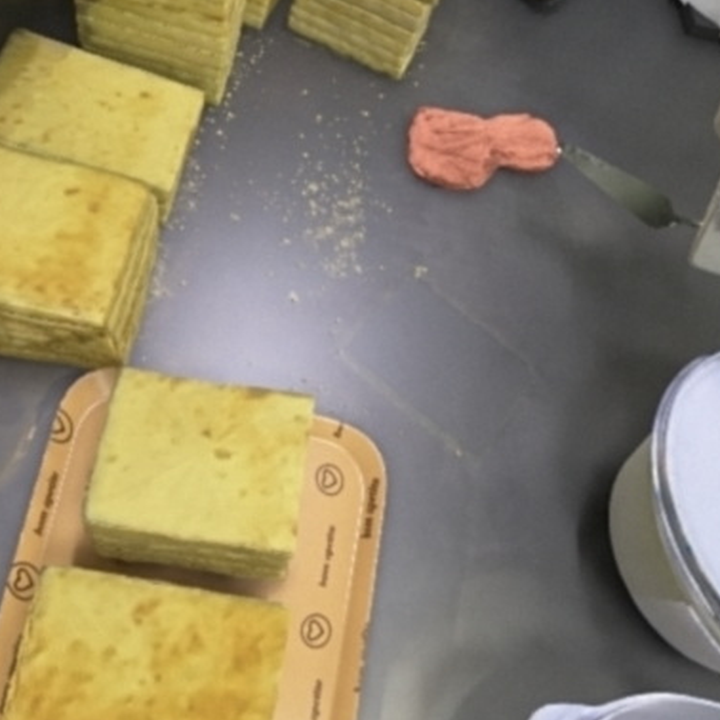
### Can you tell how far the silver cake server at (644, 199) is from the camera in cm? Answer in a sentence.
That's 63.7 centimetres.

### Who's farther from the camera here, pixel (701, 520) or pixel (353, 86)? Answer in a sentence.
It's pixel (353, 86).

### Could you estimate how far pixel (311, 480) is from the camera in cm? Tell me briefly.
Approximately 52.1 centimetres.

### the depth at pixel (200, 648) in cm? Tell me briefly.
Roughly 36.6 centimetres from the viewpoint.

